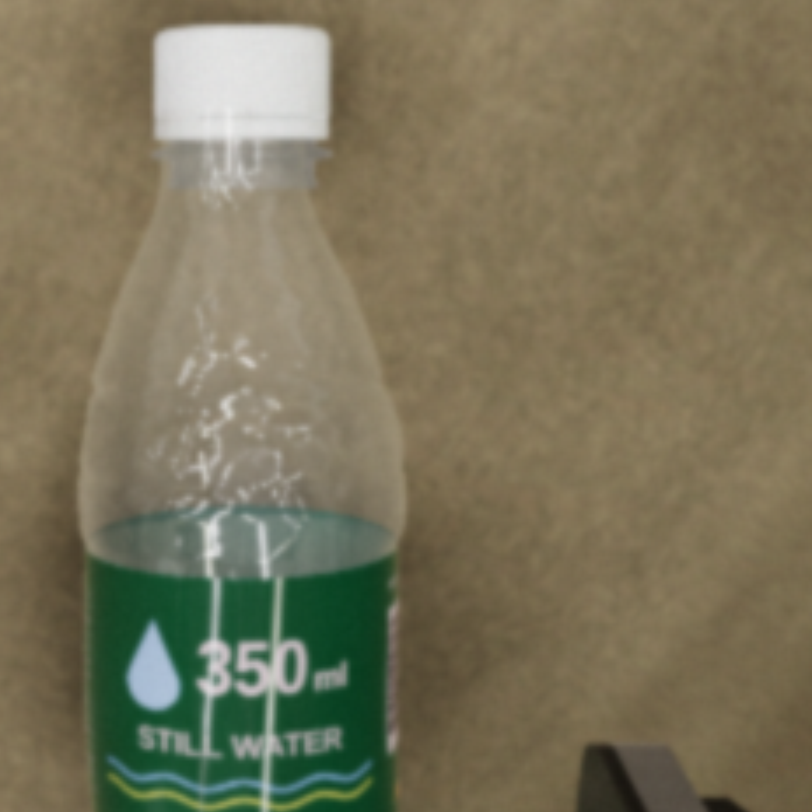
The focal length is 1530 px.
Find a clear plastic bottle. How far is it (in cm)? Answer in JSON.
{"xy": [208, 579], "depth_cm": 25.9}
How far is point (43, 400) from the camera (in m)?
0.30
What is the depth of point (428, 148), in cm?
30.2
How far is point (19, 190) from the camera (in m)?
0.29
